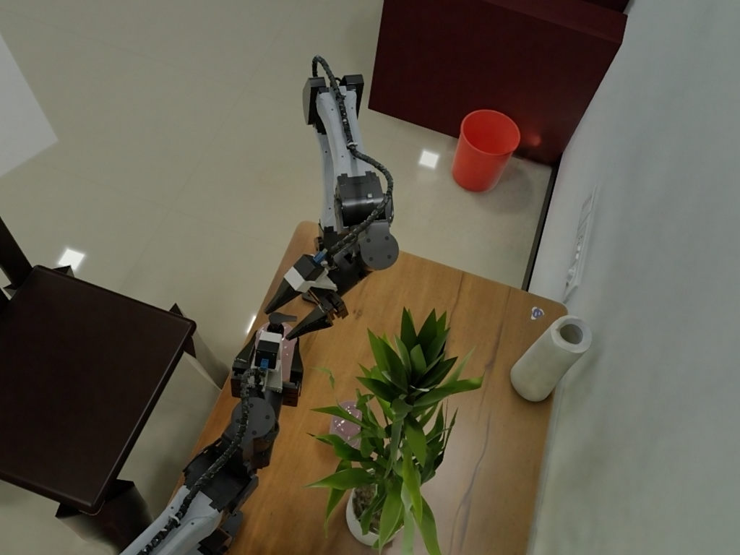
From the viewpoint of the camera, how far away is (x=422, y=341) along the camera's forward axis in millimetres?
668

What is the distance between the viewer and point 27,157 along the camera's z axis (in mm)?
2337

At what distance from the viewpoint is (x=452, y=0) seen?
2.115m

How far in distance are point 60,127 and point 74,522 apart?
1.504m

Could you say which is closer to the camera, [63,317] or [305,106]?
[305,106]

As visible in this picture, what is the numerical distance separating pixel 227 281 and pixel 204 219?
255mm

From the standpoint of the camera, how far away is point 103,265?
216.4 cm

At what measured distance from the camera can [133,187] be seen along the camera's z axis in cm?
232.3

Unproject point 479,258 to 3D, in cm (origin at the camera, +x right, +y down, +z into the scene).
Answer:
(37.4, -6.5, 233.3)

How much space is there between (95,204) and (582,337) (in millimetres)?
1720

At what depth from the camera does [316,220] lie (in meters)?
2.337

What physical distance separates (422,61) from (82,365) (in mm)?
1487

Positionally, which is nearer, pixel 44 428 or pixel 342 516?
pixel 342 516

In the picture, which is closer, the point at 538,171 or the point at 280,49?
the point at 538,171

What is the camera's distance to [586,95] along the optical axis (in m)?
2.240

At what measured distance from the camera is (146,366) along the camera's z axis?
1569 millimetres

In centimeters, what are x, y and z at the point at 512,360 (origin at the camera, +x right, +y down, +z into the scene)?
(28.6, 16.6, 136.7)
